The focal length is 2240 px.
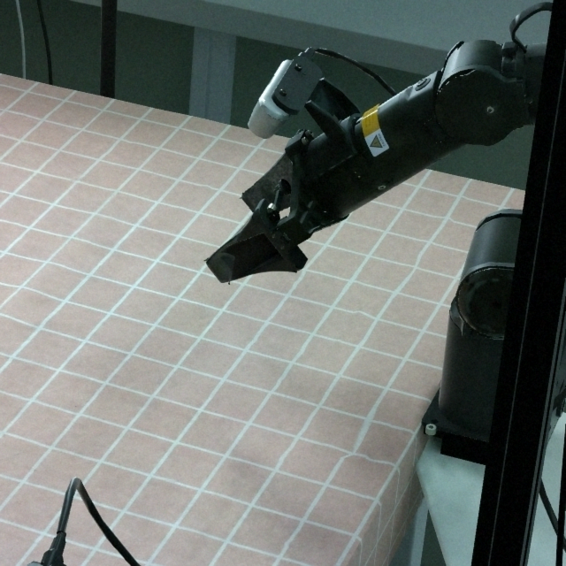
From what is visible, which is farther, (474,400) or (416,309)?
(416,309)

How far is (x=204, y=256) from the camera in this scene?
188.7 centimetres

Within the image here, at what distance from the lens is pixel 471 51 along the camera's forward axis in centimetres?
157.4

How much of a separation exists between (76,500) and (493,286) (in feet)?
1.10

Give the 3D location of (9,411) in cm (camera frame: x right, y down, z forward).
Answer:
(-20.4, 9.6, 166.3)

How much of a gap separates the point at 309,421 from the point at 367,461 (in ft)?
0.21

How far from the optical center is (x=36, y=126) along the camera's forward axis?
81.42 inches

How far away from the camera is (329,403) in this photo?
170.8 cm

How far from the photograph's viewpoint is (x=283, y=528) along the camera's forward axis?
1.57 metres

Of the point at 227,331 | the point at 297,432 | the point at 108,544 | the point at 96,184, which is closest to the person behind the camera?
the point at 108,544

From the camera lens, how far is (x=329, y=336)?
1792 millimetres

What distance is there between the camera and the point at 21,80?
214.9 centimetres

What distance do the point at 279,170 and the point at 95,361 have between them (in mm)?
206

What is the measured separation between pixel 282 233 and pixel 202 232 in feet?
1.10

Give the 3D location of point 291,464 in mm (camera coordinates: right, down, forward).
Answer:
(6, 133, 1634)

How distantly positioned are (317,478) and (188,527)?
0.378 ft

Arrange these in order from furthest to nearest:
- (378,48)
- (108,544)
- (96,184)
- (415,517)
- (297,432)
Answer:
(378,48) > (415,517) > (96,184) > (297,432) > (108,544)

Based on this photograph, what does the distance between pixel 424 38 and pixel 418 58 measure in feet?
0.08

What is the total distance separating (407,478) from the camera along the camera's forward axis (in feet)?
5.53

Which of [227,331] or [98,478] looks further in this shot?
[227,331]

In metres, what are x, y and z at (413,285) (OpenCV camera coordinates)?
(0.109, 0.002, 1.873)

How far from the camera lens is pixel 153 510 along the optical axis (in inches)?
61.88
